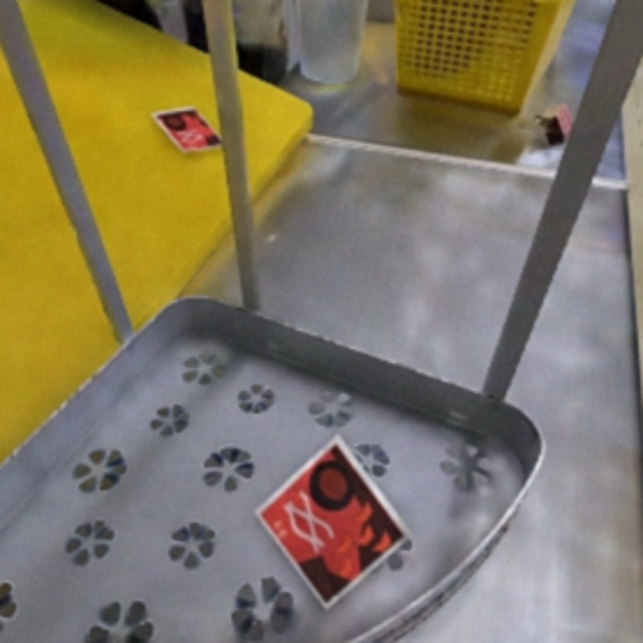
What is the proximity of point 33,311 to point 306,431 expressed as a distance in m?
0.205

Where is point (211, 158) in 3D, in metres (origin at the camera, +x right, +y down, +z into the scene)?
(-0.105, -0.148, 0.513)

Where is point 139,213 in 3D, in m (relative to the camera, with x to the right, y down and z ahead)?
(-0.150, -0.084, 0.441)

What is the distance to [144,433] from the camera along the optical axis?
0.298m

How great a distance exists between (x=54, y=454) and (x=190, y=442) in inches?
2.78

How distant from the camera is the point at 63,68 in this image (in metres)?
0.540

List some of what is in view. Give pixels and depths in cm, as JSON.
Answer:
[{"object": "red packet", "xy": [320, 523], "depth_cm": 25.3}, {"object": "yellow basket", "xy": [512, 12], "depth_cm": 60.4}]

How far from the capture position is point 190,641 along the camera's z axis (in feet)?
0.718

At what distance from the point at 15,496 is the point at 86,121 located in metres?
0.363

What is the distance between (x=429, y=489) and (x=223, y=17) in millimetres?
233

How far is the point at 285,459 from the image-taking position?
286 mm

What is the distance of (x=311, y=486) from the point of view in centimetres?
26.8

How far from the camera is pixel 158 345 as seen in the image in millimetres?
333

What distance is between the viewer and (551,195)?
204mm

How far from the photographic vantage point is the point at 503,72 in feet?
2.124
